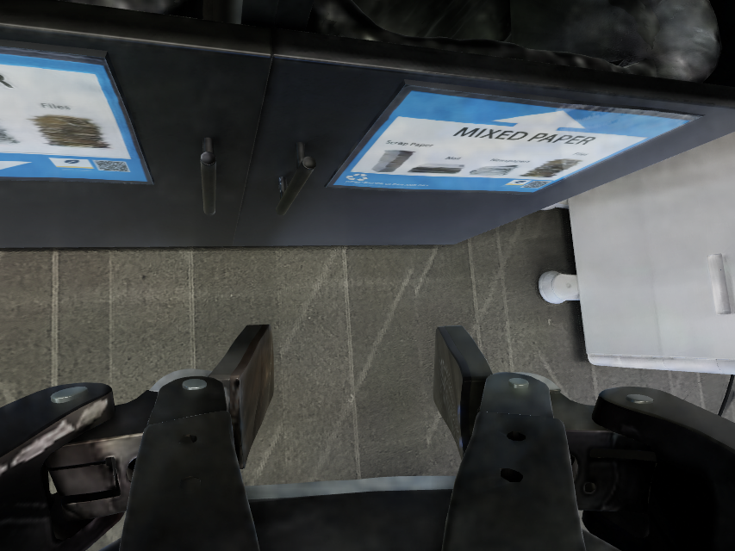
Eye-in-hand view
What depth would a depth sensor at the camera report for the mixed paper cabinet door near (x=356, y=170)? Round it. approximately 49 cm
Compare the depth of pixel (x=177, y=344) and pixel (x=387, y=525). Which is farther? pixel (x=177, y=344)
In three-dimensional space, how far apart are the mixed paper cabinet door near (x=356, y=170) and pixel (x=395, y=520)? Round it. approximately 46 cm
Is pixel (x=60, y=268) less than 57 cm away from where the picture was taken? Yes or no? no
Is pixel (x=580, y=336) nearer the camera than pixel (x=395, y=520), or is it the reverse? pixel (x=395, y=520)
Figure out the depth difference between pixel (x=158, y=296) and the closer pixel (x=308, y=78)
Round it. approximately 56 cm
